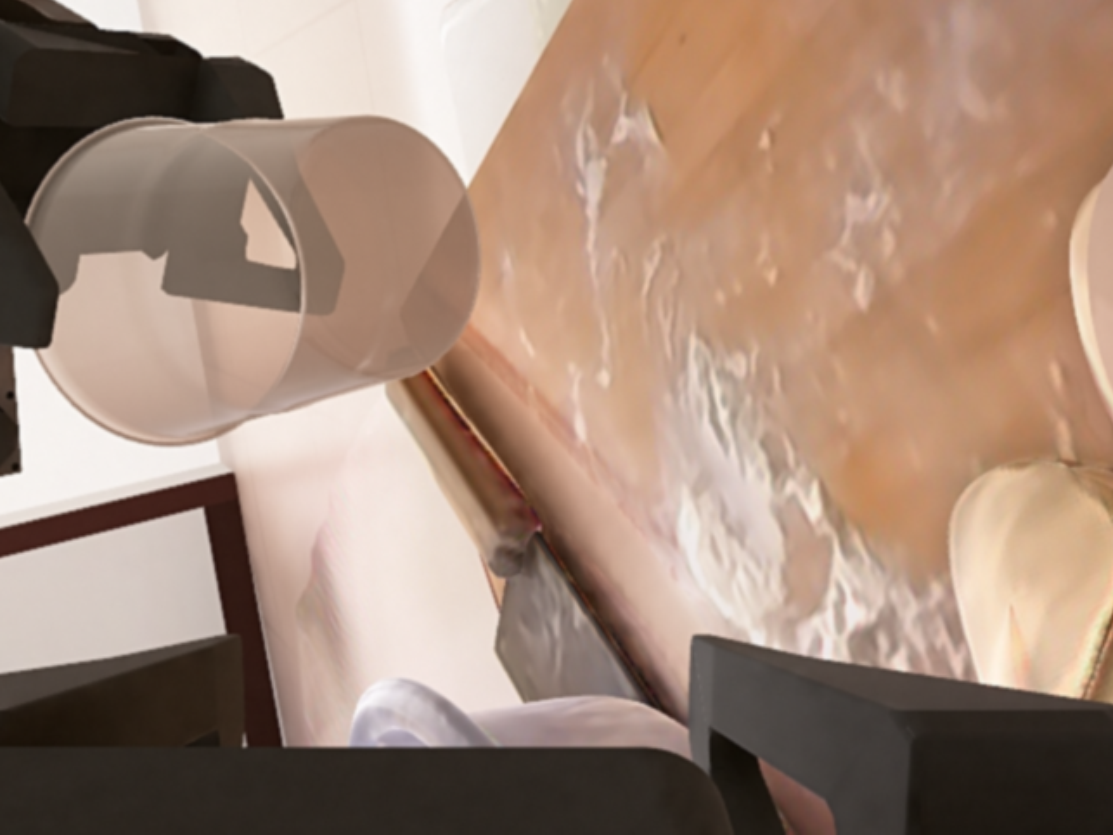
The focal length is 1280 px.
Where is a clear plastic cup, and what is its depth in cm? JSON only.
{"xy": [201, 278], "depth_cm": 23.3}
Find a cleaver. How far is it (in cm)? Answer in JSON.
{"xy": [539, 593], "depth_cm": 51.1}
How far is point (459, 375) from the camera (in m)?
0.57
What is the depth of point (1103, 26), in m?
0.24
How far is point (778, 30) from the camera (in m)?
0.33
